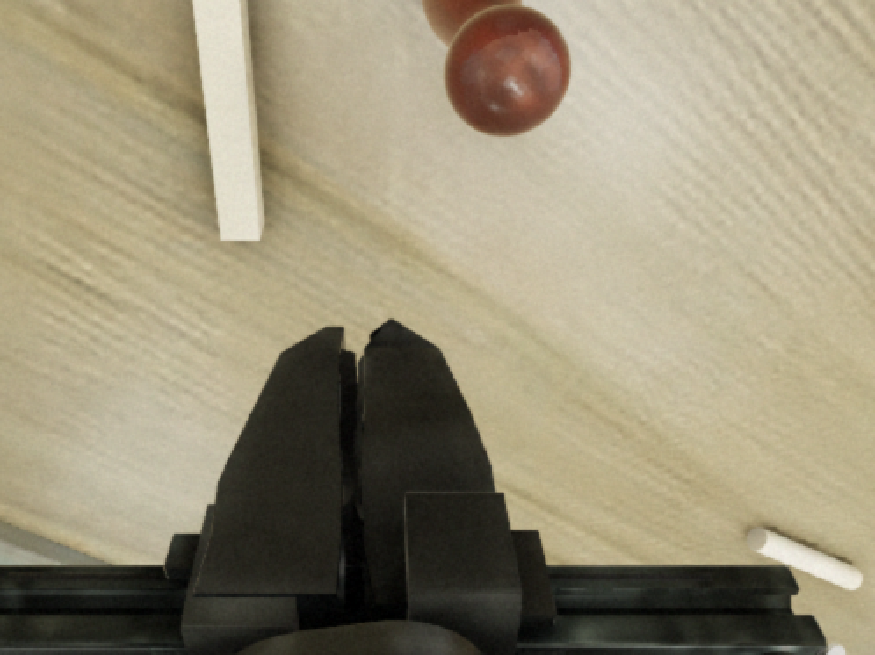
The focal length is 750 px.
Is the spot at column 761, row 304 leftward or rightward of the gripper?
right

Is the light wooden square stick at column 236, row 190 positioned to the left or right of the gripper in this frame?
left

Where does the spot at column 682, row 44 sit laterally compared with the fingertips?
right by 72 millimeters

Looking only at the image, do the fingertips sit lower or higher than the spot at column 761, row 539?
higher

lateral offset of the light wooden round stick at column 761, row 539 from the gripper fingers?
right by 138 millimeters

